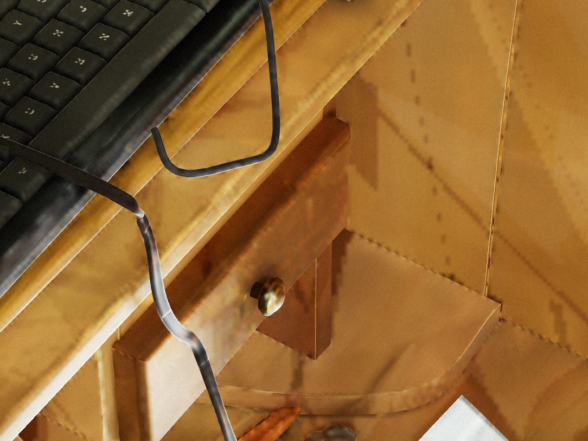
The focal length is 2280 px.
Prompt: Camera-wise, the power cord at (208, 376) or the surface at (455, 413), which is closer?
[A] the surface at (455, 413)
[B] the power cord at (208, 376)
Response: B

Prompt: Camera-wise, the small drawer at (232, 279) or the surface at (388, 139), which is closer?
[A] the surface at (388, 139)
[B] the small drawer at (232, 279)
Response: B

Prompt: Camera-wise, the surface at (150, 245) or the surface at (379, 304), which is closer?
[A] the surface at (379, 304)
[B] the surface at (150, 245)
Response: B

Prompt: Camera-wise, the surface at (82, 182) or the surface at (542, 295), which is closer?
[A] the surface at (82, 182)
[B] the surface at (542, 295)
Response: A

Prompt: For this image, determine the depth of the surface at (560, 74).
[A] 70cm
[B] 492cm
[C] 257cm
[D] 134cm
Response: D

